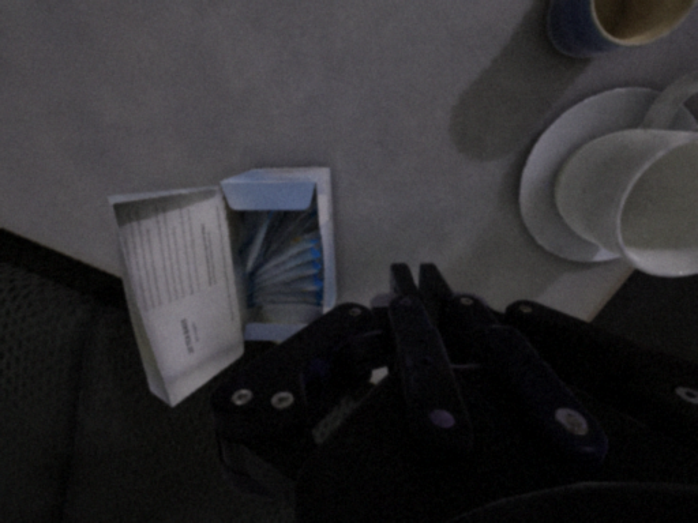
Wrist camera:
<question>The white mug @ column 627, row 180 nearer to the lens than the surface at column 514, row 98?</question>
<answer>yes</answer>
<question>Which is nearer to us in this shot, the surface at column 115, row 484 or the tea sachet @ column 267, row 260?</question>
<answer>the tea sachet @ column 267, row 260</answer>
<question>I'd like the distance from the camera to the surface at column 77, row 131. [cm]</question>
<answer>about 31.9 cm</answer>
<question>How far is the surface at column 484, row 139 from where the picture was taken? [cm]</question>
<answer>about 30.3 cm</answer>
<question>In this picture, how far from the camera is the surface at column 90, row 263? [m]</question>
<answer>about 0.368 m</answer>
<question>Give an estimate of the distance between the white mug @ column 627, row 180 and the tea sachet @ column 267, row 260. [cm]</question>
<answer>about 23.8 cm</answer>
